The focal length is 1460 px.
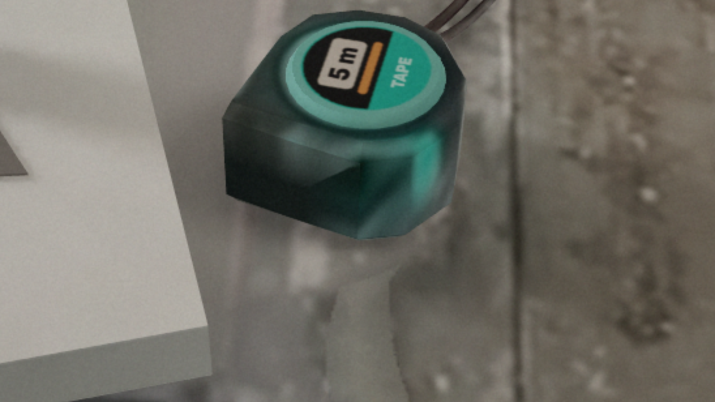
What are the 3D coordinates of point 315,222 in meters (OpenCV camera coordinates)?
(-0.013, 0.006, 0.432)

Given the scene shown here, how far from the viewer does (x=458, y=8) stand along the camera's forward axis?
0.506 meters

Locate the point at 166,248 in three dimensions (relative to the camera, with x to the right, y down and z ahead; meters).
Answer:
(-0.047, 0.012, 0.358)

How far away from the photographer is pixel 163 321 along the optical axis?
34.2cm

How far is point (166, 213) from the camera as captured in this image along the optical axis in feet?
1.203

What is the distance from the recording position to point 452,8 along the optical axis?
50.4 cm

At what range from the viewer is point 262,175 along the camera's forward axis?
42.8cm

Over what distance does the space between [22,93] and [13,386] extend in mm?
95

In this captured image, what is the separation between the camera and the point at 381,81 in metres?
0.420

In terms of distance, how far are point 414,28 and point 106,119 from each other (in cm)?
10.4

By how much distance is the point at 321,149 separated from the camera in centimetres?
41.1

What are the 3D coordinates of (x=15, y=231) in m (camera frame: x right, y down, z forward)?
(-0.086, 0.008, 0.361)

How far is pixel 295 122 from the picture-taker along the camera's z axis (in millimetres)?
412

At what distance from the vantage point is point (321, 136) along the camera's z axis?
410 mm
